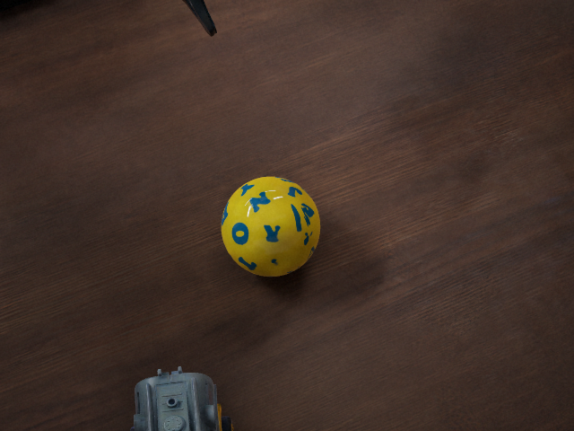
**Question:** What margin of depth does pixel 342,22 have over pixel 533,394?
1) 305 millimeters
2) 156 millimeters
**Answer:** 2)

**Question:** Distance of the yellow ball at pixel 273,206 from camera < 400 millimeters?
1) Yes
2) No
**Answer:** 2)

**Question:** please estimate depth for pixel 91,400
1) 853 millimeters
2) 536 millimeters
**Answer:** 1)

**Question:** Please tell me the depth of pixel 32,8 as seen from the camera.
1) 2184 millimeters
2) 1018 millimeters
3) 221 millimeters
4) 474 millimeters
**Answer:** 2)

**Question:** Tell me the distance from the viewpoint to pixel 359,184.
1) 446 millimeters
2) 1933 millimeters
3) 4023 millimeters
4) 928 millimeters
**Answer:** 4)

**Question:** What's the depth of pixel 488,92 in this frame?
1) 619 millimeters
2) 1502 millimeters
3) 964 millimeters
4) 398 millimeters
**Answer:** 3)

**Question:** If you stretched a string from the yellow ball at pixel 273,206 straight to pixel 512,79, how long would it be?
1) 117 millimeters
2) 230 millimeters
**Answer:** 2)

